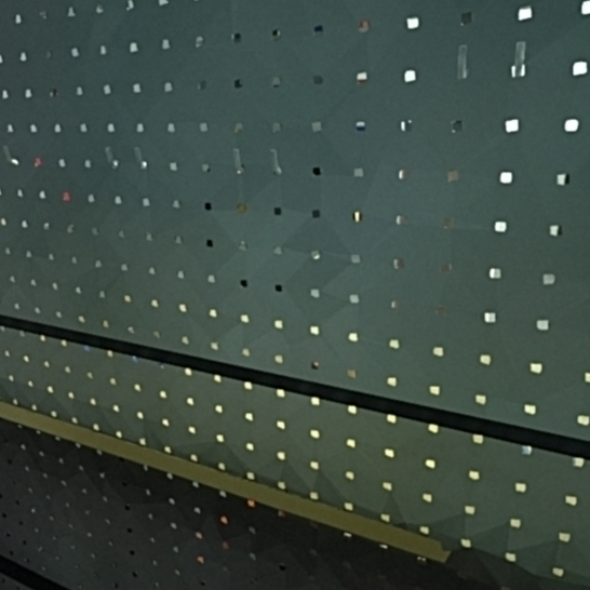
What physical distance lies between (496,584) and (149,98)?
0.376 m

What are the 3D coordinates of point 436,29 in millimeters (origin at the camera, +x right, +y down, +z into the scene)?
(69, -131, 262)

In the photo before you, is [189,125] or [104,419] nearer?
[189,125]

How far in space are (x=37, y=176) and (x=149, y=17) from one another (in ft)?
0.511

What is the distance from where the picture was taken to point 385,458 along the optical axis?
352 millimetres

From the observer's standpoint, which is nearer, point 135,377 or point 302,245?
point 302,245

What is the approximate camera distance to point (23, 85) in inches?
14.58

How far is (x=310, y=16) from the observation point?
0.281m

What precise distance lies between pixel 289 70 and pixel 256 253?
11.2 cm

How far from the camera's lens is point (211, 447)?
40.9 centimetres

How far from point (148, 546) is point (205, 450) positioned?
0.137 metres

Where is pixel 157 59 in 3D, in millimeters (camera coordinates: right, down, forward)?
(-87, -149, 323)

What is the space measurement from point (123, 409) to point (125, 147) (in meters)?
0.213

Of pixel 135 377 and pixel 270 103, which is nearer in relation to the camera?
pixel 270 103

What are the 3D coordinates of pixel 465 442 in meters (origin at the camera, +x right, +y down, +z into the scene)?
(0.099, 0.086, 0.327)

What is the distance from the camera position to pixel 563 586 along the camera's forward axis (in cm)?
33.2

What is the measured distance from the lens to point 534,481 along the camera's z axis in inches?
12.53

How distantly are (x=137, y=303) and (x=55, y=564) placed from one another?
1.113ft

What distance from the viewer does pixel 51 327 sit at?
43.2 centimetres

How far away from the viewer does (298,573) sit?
1.356 ft

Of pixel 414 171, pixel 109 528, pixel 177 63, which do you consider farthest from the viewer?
pixel 109 528

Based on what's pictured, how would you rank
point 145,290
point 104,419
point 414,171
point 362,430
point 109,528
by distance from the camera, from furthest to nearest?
point 109,528
point 104,419
point 145,290
point 362,430
point 414,171

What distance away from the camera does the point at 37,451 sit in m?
0.501
